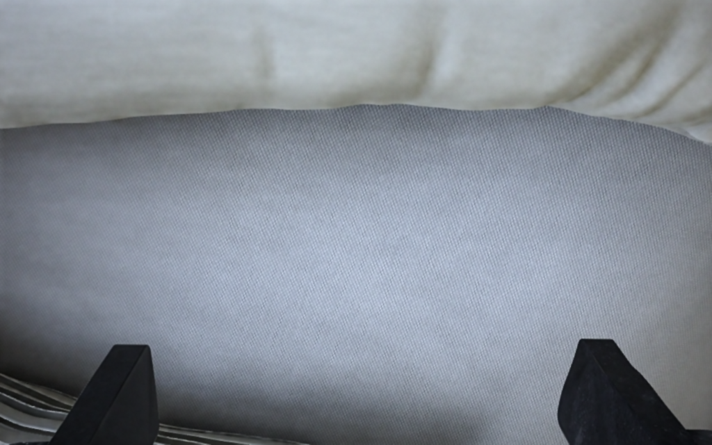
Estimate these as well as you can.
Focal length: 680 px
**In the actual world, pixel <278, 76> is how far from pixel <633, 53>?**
approximately 112 mm

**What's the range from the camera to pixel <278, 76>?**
approximately 219 mm

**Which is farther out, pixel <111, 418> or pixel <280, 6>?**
pixel <280, 6>

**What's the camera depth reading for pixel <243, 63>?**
approximately 212 mm

